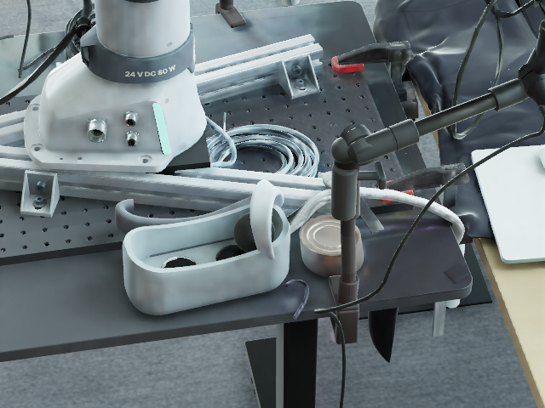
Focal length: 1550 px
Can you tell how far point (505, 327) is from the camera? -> 9.0 ft or so.
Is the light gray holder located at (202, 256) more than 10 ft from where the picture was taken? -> No
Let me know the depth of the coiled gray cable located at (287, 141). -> 6.3 ft from the camera.
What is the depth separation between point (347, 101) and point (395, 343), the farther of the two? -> Close to 2.3 ft.
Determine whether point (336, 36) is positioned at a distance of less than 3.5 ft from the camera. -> No
